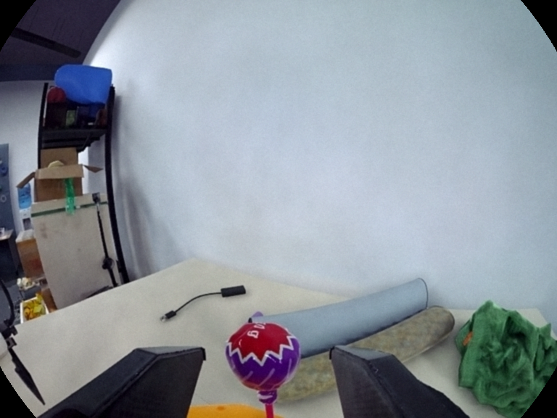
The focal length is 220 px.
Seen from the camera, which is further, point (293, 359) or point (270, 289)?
point (270, 289)

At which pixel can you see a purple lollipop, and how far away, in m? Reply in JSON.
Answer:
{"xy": [268, 363], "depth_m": 0.057}

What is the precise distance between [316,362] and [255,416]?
0.22 meters

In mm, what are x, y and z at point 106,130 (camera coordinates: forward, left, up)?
(1013, 1068, 488)

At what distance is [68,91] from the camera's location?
72.5 cm

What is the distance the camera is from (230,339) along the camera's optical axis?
2.62 inches

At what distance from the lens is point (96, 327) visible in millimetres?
334

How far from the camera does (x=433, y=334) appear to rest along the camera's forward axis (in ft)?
0.91

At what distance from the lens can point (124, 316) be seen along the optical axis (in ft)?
1.31

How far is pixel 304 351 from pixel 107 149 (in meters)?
1.45

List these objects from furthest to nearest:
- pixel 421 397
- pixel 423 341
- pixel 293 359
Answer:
pixel 423 341 > pixel 293 359 > pixel 421 397

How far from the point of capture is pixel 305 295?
1.791ft

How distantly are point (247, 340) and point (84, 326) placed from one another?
568 mm

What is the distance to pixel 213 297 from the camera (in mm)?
532

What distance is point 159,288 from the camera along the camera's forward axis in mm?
554

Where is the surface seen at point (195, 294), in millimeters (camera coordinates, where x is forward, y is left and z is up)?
(543, 227, -233)

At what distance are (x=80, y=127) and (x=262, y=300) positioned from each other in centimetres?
135.9

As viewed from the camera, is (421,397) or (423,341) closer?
(421,397)
